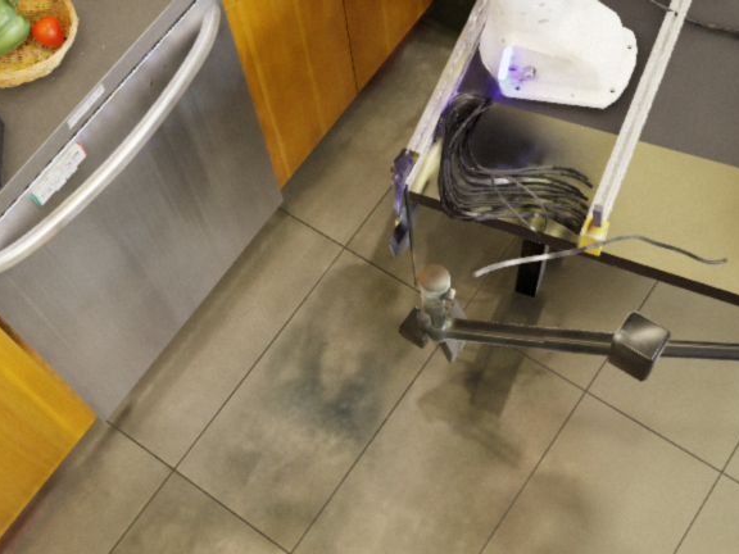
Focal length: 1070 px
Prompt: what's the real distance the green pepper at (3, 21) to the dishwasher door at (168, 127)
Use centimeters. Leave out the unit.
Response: 33

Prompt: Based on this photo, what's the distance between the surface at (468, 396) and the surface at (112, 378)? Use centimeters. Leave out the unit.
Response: 71

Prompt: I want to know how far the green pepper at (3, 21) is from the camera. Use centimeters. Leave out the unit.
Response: 149

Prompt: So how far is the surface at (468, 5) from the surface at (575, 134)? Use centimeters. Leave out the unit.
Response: 99

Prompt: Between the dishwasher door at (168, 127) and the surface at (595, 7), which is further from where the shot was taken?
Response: dishwasher door at (168, 127)

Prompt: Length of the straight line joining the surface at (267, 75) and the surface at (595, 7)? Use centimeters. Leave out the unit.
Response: 71

